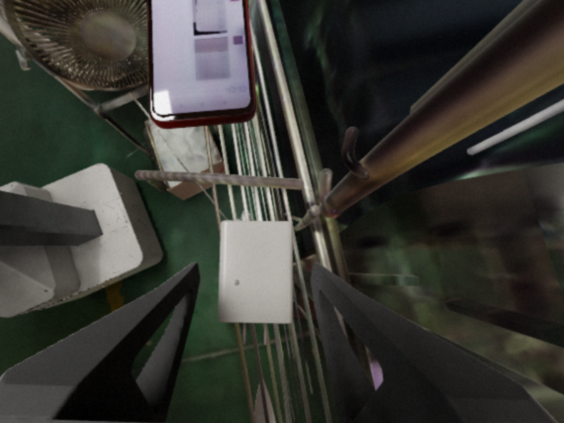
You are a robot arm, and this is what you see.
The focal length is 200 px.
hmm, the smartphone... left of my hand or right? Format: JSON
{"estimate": "left"}
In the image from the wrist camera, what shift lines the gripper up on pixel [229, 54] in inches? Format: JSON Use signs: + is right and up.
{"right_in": -0.8, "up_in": 4.7}
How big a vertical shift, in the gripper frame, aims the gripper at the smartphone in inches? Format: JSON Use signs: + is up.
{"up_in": 5.5}
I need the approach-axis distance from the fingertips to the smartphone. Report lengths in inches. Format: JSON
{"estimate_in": 4.6}
